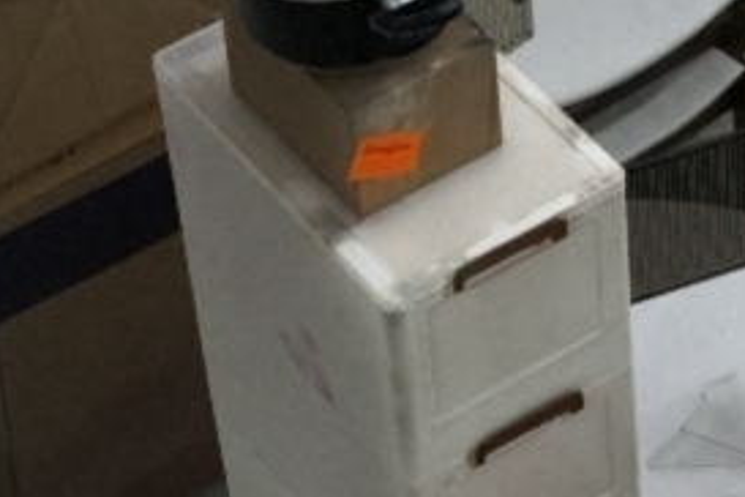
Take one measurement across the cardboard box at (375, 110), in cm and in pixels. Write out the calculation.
Actual size ≈ 29.9 cm
Endpoints: (232, 91), (501, 128)
Size in pixels = √((501 - 232)² + (128 - 91)²) = 272 px
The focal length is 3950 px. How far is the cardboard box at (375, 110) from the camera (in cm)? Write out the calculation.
Distance from the camera = focal length · actual size / size in pixels = 3950 · 29.9 / 272 = 434.2 cm
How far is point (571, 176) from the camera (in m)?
4.068
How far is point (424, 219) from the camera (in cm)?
404.5
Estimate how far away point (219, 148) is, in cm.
418.3
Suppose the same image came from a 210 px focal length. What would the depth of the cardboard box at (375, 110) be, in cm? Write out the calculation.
Distance from the camera = focal length · actual size / size in pixels = 210 · 29.9 / 272 = 23.1 cm
